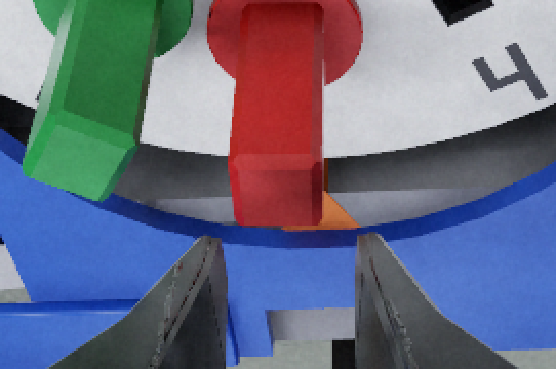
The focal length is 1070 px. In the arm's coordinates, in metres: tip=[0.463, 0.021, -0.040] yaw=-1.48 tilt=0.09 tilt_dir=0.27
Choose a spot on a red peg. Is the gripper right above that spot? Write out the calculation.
Red peg: at (282, 70)
Spot straight below the gripper: (287, 188)
Error right in the picture ≈ -0.002 m
Error up in the picture ≈ 0.005 m
Picture right, in the arm's axes = (cos(yaw), sin(yaw)) = (cos(-1.48), sin(-1.48)) = (0.091, -0.996)
Picture up, in the arm's axes = (-sin(yaw), cos(yaw)) = (0.996, 0.091)
Move = error right · picture right + error up · picture up = -0.002 · (0.091, -0.996) + 0.005 · (0.996, 0.091) = (0.005, 0.002) m
Target = tip + move = (0.463, 0.021) + (0.005, 0.002) = (0.468, 0.023) m
Length of the move = √(0.005² + 0.002²) = 0.005 m
Lined up (within 0.02 m)? 0.005 < 0.02, so yes
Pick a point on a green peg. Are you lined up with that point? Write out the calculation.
Green peg: at (124, 9)
Spot straight below the gripper: (287, 188)
Error right in the picture ≈ -0.025 m
Error up in the picture ≈ 0.011 m
Picture right, in the arm's axes = (cos(yaw), sin(yaw)) = (cos(-1.48), sin(-1.48)) = (0.091, -0.996)
Picture up, in the arm's axes = (-sin(yaw), cos(yaw)) = (0.996, 0.091)
Move = error right · picture right + error up · picture up = -0.025 · (0.091, -0.996) + 0.011 · (0.996, 0.091) = (0.009, 0.026) m
Target = tip + move = (0.463, 0.021) + (0.009, 0.026) = (0.472, 0.047) m
Length of the move = √(0.009² + 0.026²) = 0.028 m
Lined up (within 0.02 m)? 0.028 ≥ 0.02, so no
